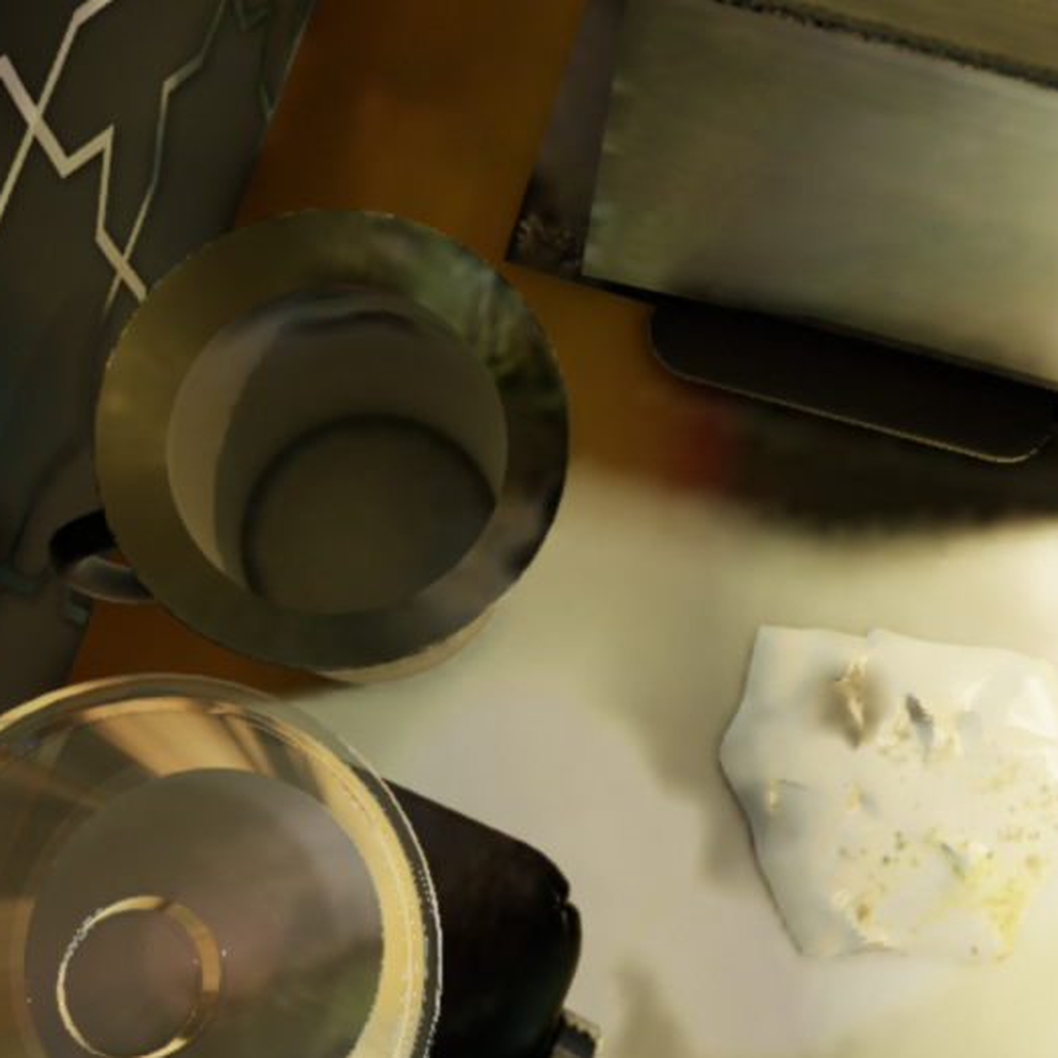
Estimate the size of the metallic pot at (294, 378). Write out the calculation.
Physical size ≈ 13.1 cm
Opposite edges: (105, 364), (557, 514)
Size in pixels = sqrt((557 - 105)^2 + (514 - 364)^2) = 476 px
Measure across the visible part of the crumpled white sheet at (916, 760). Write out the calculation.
Physical size ≈ 11.4 cm
Opposite edges: (912, 954), (920, 640)
Size in pixels = sqrt((920 - 912)^2 + (954 - 640)^2) = 314 px
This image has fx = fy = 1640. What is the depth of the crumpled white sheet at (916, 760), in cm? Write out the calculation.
Distance = focal length * physical size / size in pixels = 1640 * 11.4 / 314 = 59.5 cm
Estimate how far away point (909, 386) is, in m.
0.648
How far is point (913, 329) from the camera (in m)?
0.599
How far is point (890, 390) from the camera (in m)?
0.647
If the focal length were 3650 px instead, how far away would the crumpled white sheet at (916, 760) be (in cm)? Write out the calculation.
Distance = focal length * physical size / size in pixels = 3650 * 11.4 / 314 = 132.5 cm
